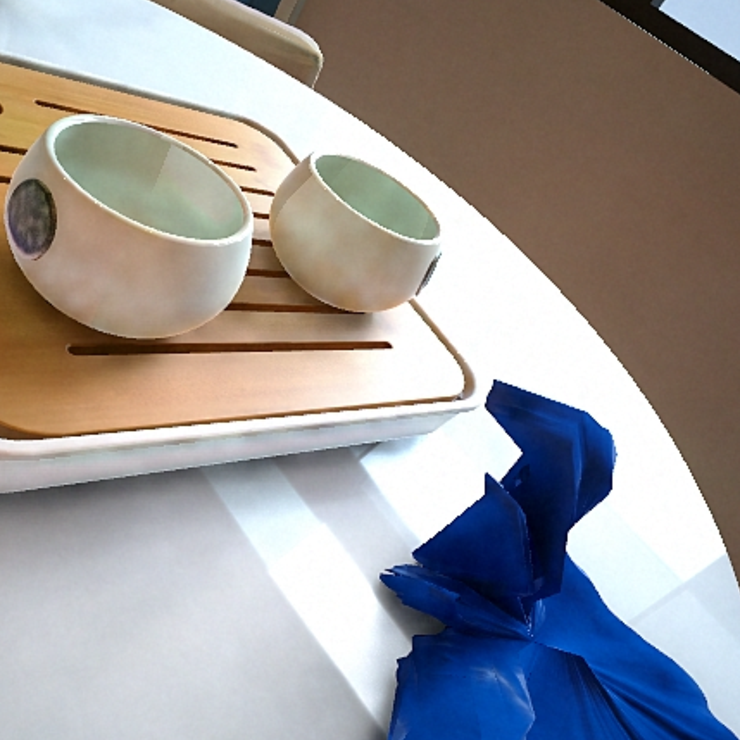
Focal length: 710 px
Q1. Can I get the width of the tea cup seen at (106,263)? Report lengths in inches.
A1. 2.4 inches

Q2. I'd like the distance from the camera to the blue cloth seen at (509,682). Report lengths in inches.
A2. 7.0 inches

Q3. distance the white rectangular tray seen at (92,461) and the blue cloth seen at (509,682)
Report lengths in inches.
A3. 4.6 inches

